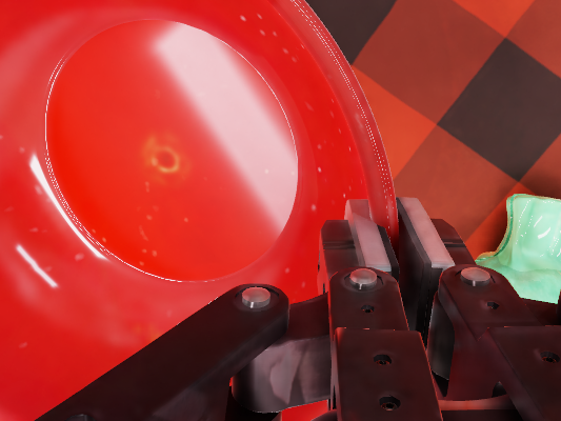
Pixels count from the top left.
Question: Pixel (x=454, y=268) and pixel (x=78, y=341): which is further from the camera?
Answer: pixel (x=78, y=341)

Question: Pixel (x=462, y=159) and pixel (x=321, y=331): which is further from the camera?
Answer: pixel (x=462, y=159)

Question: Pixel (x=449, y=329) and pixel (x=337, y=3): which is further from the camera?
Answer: pixel (x=337, y=3)

